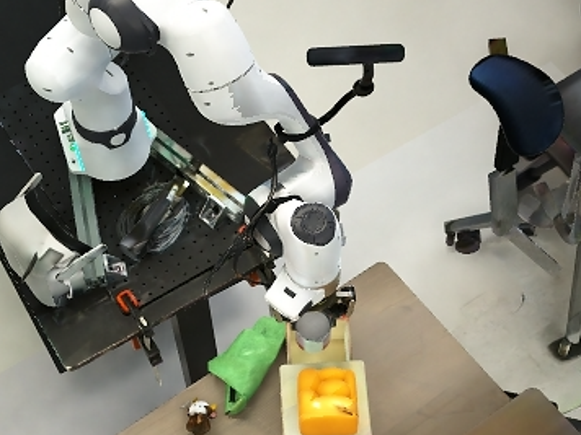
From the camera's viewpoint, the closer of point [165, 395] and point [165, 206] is point [165, 206].
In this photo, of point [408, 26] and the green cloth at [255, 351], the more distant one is point [408, 26].
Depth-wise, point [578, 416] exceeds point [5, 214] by 0.8 m.
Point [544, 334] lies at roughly 3.1 m from the camera.
